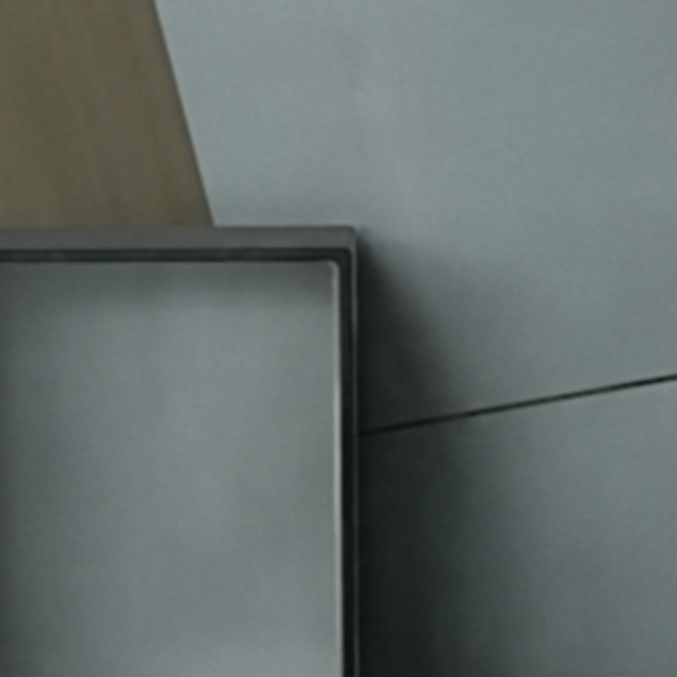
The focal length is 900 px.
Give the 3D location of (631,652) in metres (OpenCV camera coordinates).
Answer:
(0.053, 0.056, 0.167)

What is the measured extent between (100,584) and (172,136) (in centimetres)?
9.8

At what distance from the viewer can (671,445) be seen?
0.158 meters

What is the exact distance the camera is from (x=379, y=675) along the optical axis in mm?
195

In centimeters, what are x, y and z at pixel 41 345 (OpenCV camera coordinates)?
(-6.0, 0.1, 18.4)

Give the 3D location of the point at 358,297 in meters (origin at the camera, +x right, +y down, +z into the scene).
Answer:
(0.004, -0.009, 0.183)

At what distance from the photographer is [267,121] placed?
0.614 ft

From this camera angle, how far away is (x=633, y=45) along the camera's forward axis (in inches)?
5.91

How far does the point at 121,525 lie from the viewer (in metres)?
0.190

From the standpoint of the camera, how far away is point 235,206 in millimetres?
194

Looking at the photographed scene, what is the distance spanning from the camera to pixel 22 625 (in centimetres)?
19.5

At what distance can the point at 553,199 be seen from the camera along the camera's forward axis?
161 millimetres

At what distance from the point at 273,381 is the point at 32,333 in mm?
50

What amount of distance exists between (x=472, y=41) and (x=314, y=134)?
0.124 ft

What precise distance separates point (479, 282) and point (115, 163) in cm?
9.5

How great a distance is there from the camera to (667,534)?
0.161m
